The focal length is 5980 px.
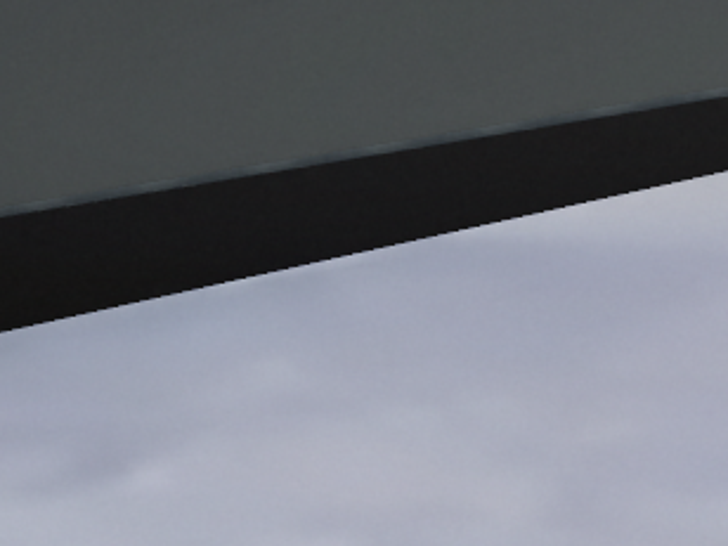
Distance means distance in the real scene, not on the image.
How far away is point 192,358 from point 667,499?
0.260 feet

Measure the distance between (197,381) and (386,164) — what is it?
0.126 metres

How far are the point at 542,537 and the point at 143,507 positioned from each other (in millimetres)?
54

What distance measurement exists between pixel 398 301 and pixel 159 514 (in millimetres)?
76

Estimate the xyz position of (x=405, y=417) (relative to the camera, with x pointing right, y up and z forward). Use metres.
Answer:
(0.006, -0.020, 0.833)

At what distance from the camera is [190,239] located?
93.5 centimetres

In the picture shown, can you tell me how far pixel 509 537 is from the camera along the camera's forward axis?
2.621 ft

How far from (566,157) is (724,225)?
0.250ft

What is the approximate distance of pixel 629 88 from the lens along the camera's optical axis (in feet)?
3.267

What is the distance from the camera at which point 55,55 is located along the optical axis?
3.309ft

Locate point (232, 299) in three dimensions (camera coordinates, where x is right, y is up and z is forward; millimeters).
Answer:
(-19, -4, 868)

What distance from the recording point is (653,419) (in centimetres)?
83.2

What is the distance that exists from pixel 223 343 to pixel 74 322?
0.023 meters

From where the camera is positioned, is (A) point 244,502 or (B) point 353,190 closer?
(A) point 244,502

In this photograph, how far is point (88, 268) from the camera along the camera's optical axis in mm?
925

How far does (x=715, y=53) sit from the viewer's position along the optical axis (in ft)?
3.314

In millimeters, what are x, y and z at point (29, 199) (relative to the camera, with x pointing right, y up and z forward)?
(-53, 12, 954)

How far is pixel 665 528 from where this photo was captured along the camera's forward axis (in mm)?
802

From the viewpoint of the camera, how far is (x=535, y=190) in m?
0.953

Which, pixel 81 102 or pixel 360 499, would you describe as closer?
pixel 360 499
